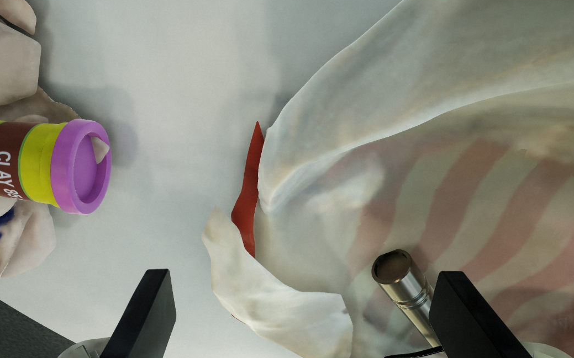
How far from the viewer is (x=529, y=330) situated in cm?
24.2

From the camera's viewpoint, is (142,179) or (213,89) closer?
(213,89)

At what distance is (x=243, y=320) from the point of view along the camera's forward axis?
225 millimetres

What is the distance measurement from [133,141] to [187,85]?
52 millimetres

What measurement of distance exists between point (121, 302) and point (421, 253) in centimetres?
25.0

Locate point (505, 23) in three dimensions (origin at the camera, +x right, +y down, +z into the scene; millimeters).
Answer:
(48, -34, 82)

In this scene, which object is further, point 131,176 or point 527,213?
point 131,176

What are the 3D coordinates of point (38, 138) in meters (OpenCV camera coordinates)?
(-0.119, -0.020, 0.165)

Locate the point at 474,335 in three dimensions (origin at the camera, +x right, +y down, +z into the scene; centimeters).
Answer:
(4.9, 4.2, 9.3)

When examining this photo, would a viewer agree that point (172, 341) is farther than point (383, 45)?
Yes

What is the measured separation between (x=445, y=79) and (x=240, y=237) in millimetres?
103

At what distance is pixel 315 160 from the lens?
122 mm

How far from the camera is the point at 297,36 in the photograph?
16.6 centimetres

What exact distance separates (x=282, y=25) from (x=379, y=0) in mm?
43

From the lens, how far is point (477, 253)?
0.723 feet

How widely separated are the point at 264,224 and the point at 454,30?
0.137 meters

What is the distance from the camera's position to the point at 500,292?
23.5 cm

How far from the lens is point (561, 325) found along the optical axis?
227 millimetres

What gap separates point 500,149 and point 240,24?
5.52 inches

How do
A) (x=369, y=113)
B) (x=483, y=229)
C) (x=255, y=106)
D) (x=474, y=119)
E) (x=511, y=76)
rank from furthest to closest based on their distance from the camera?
(x=483, y=229) > (x=255, y=106) > (x=474, y=119) > (x=369, y=113) > (x=511, y=76)

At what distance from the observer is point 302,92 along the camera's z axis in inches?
5.01

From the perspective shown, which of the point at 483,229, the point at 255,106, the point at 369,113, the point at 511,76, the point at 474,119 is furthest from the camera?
the point at 483,229

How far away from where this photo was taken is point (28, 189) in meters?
0.165
